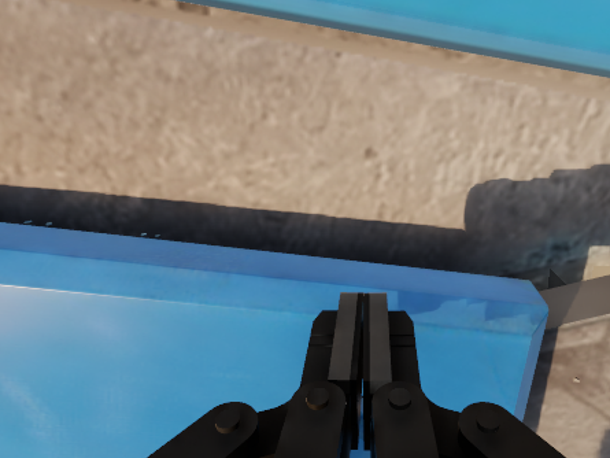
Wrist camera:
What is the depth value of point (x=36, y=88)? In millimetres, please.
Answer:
213 mm
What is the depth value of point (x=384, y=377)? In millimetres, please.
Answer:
130 mm
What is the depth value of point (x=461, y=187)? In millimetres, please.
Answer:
220 mm
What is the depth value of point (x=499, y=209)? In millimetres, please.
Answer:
223 mm
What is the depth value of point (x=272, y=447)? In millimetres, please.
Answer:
121 mm
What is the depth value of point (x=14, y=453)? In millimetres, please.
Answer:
217 mm
